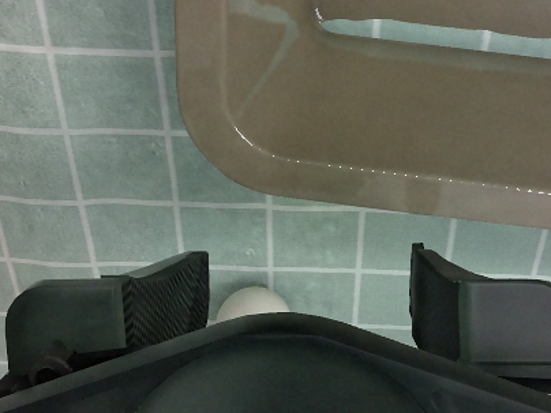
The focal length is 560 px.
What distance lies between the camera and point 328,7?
23.1cm

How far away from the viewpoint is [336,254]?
30.2 centimetres

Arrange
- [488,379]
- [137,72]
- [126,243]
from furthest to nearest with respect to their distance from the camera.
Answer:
1. [126,243]
2. [137,72]
3. [488,379]

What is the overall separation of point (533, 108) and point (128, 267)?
224mm

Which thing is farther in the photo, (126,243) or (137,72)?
(126,243)

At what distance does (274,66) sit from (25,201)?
0.553 feet

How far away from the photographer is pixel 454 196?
17.3 centimetres

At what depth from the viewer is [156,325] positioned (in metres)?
0.139

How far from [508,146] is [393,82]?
0.051 metres

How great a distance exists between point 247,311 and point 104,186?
0.315 feet

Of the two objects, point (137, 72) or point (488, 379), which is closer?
point (488, 379)

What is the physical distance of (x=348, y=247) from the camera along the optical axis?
0.980 ft

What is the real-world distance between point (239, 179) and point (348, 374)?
0.100 m

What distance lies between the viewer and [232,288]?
31.9 cm

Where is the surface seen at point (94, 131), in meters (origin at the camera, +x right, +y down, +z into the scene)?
(-0.085, -0.036, 0.276)

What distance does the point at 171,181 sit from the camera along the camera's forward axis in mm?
288

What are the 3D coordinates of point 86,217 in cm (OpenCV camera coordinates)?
(-9.6, 0.5, 30.2)

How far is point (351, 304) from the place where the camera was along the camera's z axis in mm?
320

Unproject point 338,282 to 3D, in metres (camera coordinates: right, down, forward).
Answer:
(0.036, 0.042, 0.312)

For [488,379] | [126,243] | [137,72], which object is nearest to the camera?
[488,379]

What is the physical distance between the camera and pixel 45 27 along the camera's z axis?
24.9 cm

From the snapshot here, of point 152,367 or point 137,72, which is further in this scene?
point 137,72

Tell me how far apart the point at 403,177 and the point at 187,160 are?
0.137 m
